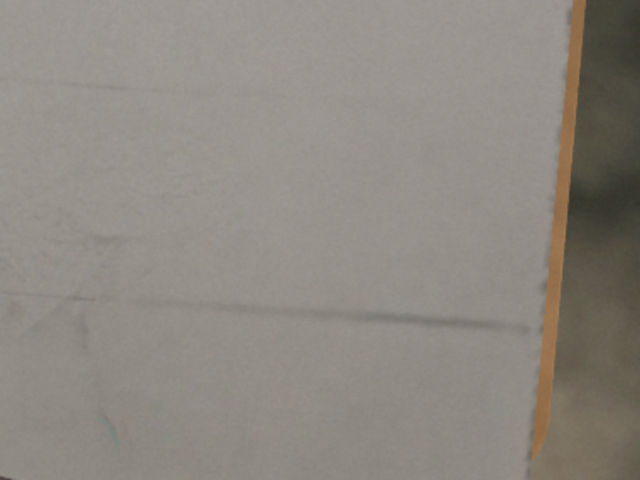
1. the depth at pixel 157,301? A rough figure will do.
Approx. 0.41 m
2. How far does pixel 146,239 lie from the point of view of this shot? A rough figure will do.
Approx. 0.41 m
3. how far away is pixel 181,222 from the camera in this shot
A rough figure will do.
Approx. 0.41 m
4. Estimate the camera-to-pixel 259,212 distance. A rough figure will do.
Approx. 0.41 m
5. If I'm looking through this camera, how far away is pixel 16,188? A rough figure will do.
Approx. 0.41 m
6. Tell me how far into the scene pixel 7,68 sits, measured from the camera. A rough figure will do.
Approx. 0.40 m
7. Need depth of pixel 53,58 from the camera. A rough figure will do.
Approx. 0.40 m
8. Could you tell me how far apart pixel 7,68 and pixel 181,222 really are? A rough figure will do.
Approx. 0.10 m
